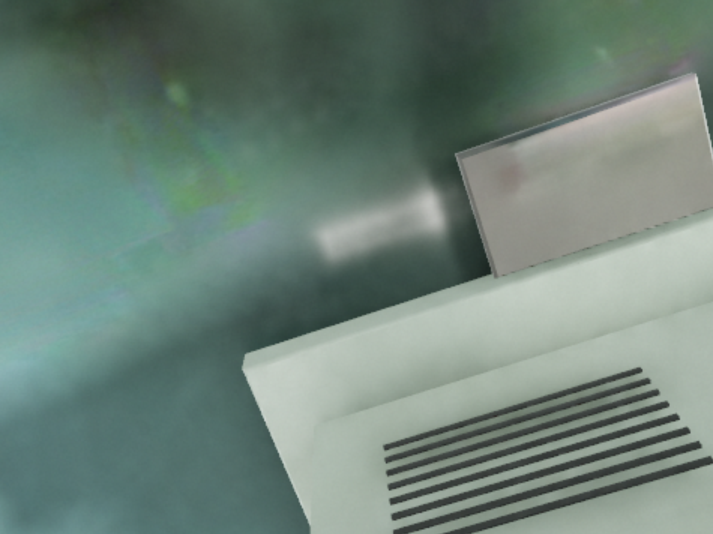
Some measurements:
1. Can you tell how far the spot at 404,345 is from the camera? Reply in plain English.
Roughly 101.4 centimeters.
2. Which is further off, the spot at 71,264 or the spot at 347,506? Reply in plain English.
The spot at 71,264 is the farther one.
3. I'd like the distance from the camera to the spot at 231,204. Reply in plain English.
It's about 100.1 centimeters away.
